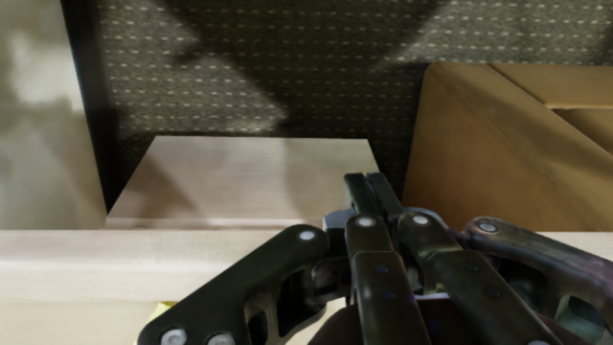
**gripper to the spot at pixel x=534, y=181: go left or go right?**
Right!

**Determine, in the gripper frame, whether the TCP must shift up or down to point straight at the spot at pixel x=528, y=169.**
Go down.

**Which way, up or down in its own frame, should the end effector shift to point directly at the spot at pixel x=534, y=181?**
Shift down.

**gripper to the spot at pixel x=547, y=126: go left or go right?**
Right!

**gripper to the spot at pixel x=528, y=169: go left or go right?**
Right!

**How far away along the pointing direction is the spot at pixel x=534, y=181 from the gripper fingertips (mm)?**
Still 211 millimeters.

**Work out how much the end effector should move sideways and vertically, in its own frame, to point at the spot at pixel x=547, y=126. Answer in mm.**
The gripper should go 276 millimeters to the right and 73 millimeters down.

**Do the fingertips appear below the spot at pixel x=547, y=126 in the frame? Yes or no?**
Yes.

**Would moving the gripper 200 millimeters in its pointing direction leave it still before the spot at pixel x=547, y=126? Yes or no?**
yes

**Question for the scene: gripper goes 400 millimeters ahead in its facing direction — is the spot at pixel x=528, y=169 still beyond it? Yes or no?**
no

